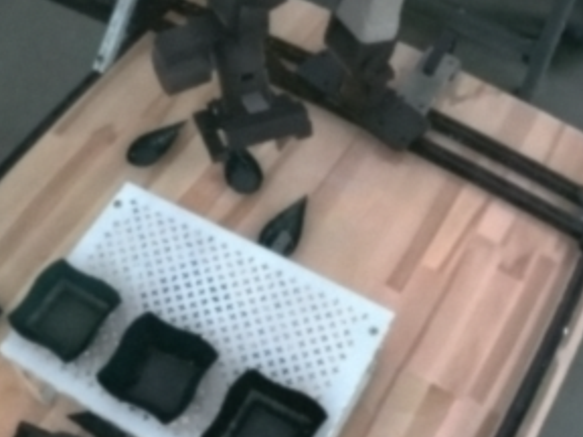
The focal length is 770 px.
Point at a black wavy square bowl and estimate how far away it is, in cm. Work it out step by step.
Pixel: (144, 357)
Edge pixels: (133, 405), (180, 327)
Size in the image = √((180 − 133)² + (405 − 327)²) = 91 px
Real size ≈ 8.3 cm
Distance = focal length × real size / size in the image = 770 × 8.3 / 91 = 70.2 cm
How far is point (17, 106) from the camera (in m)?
2.20
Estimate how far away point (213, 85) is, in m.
1.09
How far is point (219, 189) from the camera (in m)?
1.00
